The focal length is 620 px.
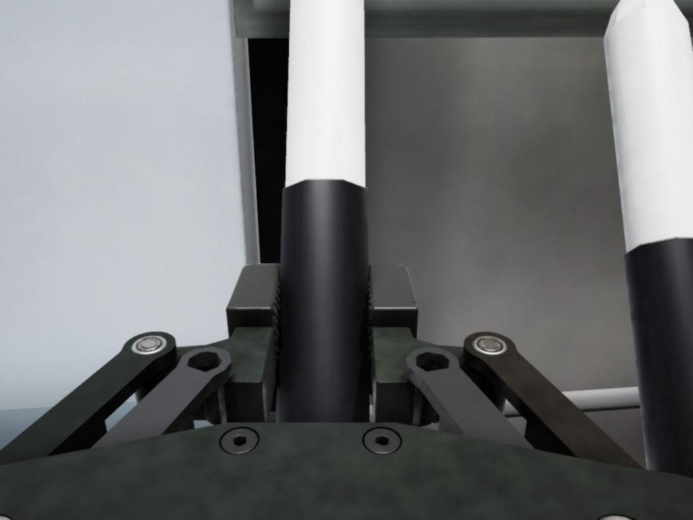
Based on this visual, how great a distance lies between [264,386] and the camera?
94 millimetres

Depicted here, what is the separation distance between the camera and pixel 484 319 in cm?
62.2

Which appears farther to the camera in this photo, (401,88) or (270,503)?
(401,88)

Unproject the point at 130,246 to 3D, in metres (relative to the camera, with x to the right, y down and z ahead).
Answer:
(-0.131, -0.008, 0.377)

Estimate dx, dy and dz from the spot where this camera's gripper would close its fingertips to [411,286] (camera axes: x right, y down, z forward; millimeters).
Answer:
(15, -5, -11)

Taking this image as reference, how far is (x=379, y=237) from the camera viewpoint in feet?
1.894

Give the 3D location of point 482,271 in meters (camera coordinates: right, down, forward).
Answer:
(0.131, 0.011, 0.598)

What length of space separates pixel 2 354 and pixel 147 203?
0.144 metres

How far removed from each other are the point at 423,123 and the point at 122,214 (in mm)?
273

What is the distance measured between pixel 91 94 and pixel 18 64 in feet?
0.123

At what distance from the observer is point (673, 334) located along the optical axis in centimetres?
10.8

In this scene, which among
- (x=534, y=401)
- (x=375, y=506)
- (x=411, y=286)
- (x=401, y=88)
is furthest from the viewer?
(x=401, y=88)

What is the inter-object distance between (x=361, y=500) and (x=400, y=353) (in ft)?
0.122

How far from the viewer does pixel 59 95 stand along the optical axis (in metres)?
0.334

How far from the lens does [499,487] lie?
0.208 feet

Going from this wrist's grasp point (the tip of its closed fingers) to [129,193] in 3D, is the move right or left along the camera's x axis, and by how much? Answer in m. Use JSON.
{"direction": "left", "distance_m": 0.123}

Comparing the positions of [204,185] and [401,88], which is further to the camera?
[401,88]

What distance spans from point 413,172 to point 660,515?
501 mm

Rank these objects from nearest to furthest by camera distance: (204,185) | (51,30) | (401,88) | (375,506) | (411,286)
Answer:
1. (375,506)
2. (411,286)
3. (51,30)
4. (204,185)
5. (401,88)

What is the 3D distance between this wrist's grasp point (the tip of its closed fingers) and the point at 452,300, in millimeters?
502

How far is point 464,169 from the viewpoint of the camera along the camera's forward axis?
0.551 meters

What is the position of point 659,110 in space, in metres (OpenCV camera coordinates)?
(0.060, -0.029, 0.118)

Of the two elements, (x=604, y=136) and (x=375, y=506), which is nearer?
(x=375, y=506)

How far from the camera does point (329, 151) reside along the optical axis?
0.113 metres

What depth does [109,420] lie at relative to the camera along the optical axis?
0.431m

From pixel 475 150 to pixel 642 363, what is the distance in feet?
1.475

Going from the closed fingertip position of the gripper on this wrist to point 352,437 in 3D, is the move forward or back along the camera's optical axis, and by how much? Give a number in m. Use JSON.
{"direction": "back", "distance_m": 0.051}
